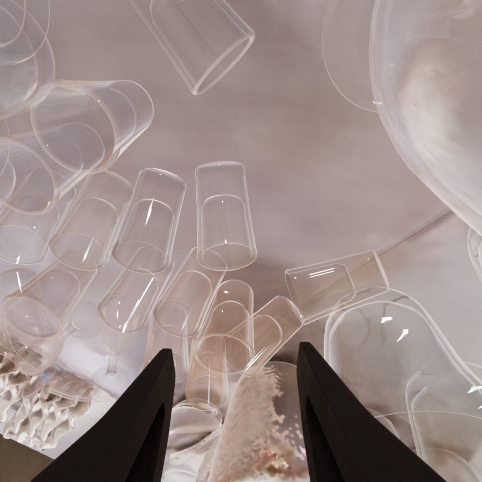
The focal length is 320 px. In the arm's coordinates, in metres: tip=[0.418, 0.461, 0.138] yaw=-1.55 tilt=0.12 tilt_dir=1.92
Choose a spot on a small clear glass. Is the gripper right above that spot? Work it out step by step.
Small clear glass: at (217, 220)
Going straight down, the gripper lands at: (257, 217)
Error right in the picture ≈ -0.018 m
Error up in the picture ≈ 0.012 m
Picture right, in the arm's axes = (cos(yaw), sin(yaw)) = (cos(-1.55), sin(-1.55)) = (0.021, -1.000)
Picture up, in the arm's axes = (-sin(yaw), cos(yaw)) = (1.000, 0.021)
Move = error right × picture right + error up × picture up = -0.018 × (0.021, -1.000) + 0.012 × (1.000, 0.021) = (0.012, 0.018) m
Target = tip + move = (0.418, 0.461) + (0.012, 0.018) = (0.430, 0.479) m
Distance to move = √(0.012² + 0.018²) = 0.022 m
Lined up (within 0.02 m)? 0.022 ≥ 0.02, so no
